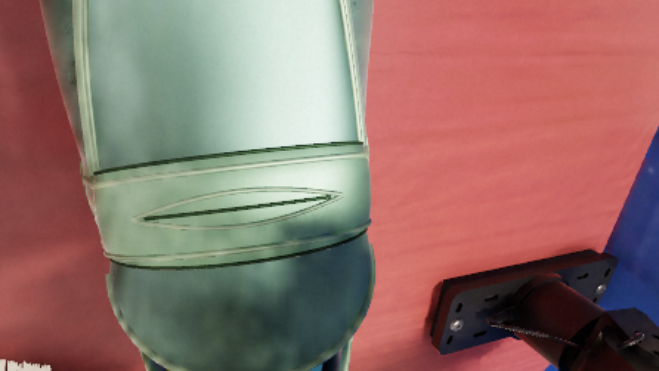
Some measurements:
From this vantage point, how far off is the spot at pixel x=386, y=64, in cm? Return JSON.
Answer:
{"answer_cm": 31.1}
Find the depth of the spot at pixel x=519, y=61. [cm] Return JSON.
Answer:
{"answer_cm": 36.1}
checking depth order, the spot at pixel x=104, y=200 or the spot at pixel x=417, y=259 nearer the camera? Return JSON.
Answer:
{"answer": "spot at pixel x=104, y=200"}
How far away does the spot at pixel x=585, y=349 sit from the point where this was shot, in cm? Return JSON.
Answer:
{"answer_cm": 37.6}
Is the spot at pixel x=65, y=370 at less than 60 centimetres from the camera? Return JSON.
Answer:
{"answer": true}
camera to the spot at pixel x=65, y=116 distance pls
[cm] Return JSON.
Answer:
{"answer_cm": 23.3}
